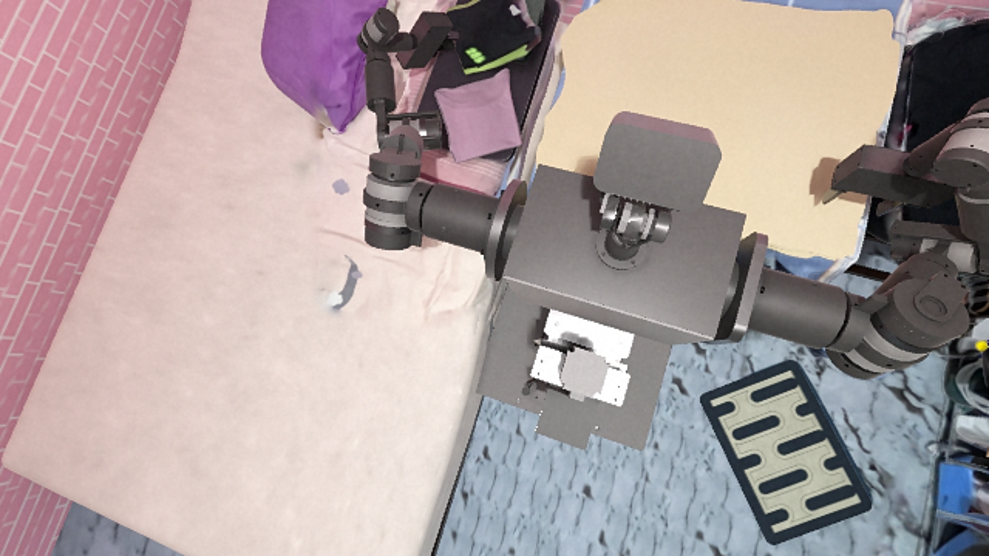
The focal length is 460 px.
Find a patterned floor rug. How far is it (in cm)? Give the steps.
Location: (784, 450)
Endpoints: (735, 476), (832, 430)
Apparent span = √((832 − 735)² + (476 − 430)²) = 107 px
Physical span ≈ 36.2 cm
Distance = focal length × physical span / apparent span = 460 × 36.2 / 107 = 155.6 cm
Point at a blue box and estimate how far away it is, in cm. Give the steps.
Location: (957, 481)
Endpoints: (962, 513), (971, 468)
Apparent span = √((971 − 962)² + (513 − 468)²) = 46 px
Physical span ≈ 13.7 cm
Distance = focal length × physical span / apparent span = 460 × 13.7 / 46 = 137.0 cm
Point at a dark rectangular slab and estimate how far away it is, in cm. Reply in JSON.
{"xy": [447, 73], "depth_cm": 133.1}
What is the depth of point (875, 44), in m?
1.00
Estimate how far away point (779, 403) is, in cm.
159.4
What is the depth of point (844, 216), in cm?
95.2
